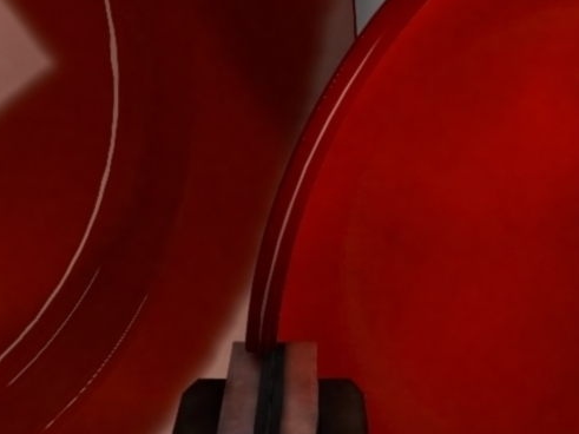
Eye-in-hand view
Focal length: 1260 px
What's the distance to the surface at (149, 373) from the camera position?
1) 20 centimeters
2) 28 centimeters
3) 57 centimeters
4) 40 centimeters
2)
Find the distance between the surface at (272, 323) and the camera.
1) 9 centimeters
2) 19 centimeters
2)
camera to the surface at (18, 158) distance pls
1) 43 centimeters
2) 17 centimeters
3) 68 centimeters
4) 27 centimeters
4)
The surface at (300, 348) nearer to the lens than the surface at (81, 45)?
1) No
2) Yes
2)
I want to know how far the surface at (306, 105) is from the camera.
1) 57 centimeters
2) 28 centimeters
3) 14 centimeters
2)
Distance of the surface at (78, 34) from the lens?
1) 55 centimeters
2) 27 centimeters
2)
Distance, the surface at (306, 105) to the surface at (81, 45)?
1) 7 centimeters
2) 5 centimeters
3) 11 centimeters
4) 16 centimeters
2)
